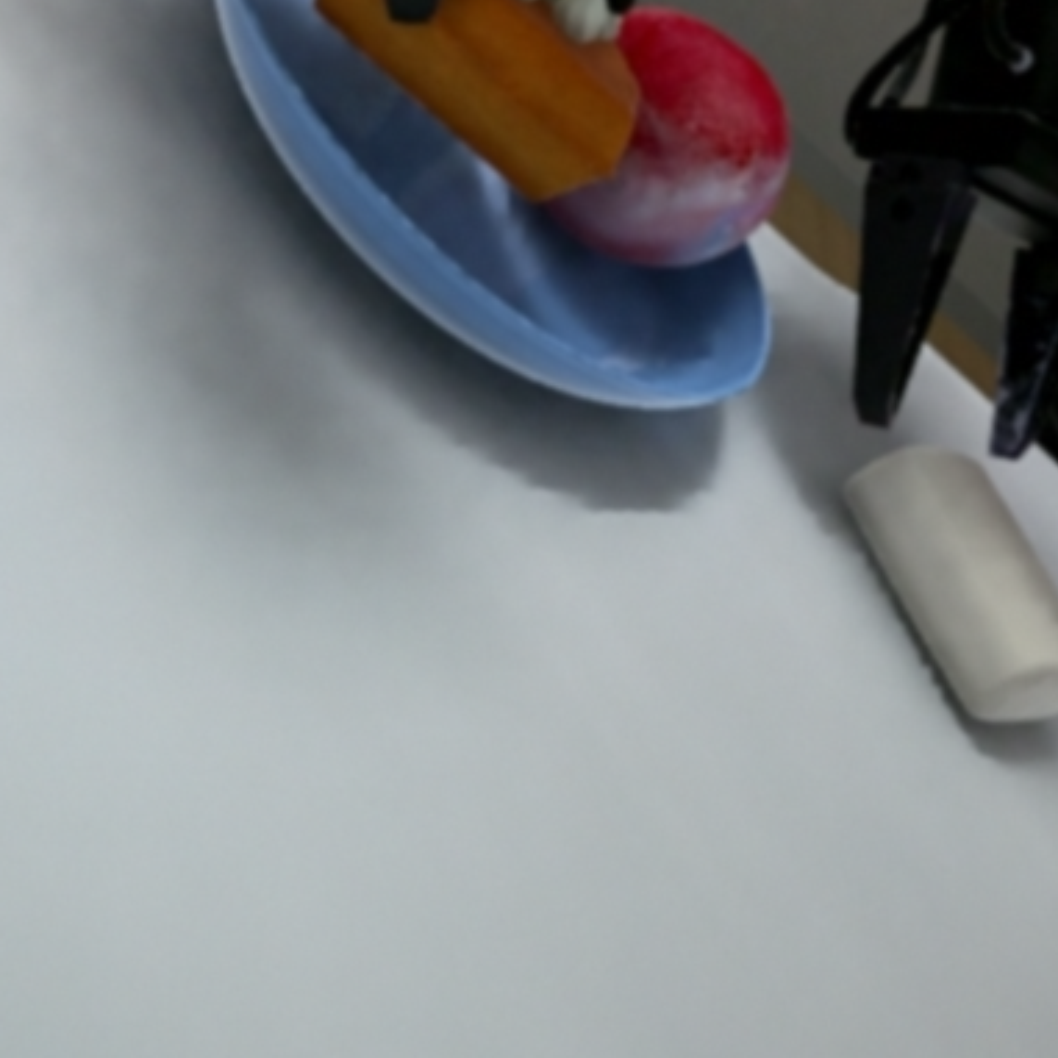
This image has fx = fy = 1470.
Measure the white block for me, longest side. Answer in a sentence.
At its longest, the white block measures roughly 9.1 centimeters.
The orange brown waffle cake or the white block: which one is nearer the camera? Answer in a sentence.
In the depth comparison of the orange brown waffle cake and the white block, the closer one is the orange brown waffle cake.
